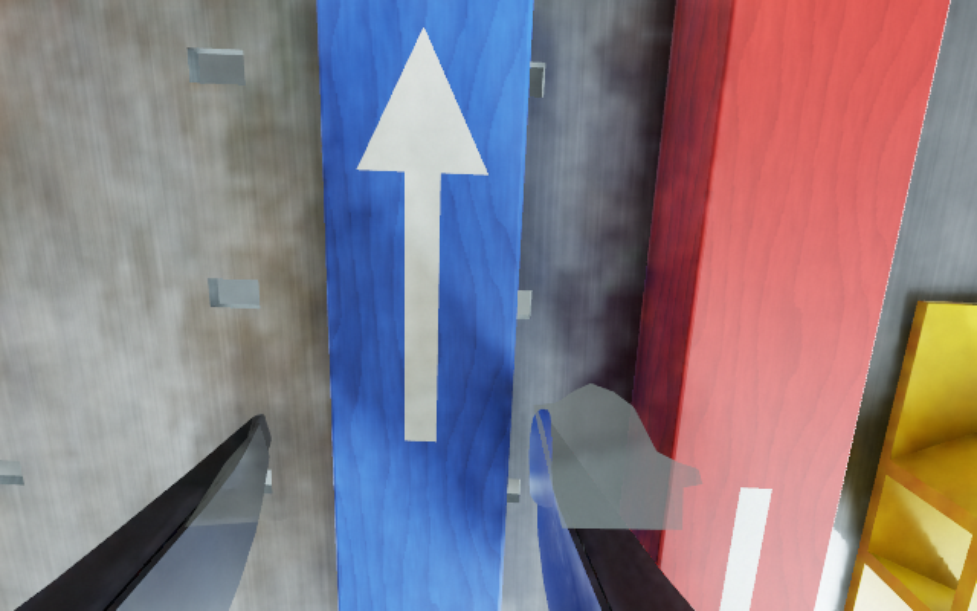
[request] From the wrist camera view, is point [263, 147] on the gripper's left side? (Y/N)
[reply] Y.
[request] From the wrist camera view, is point [931, 269] on the gripper's left side? (Y/N)
[reply] N.
[request] From the wrist camera view, is point [658, 158] on the gripper's left side? (Y/N)
[reply] N.
[request] What's the along-axis gap between the gripper tips and point [658, 158]? Give it in centimetres. Leave out the unit.
[reply] 2.6
[request] depth from camera for point [931, 269]
Give it in centimetres. Leave out the unit.
[reply] 11.2
[request] find the forward offset of point [263, 147] from the fingertips along the gripper's axis
Give it in centimetres. Leave out the unit.
[reply] 3.2
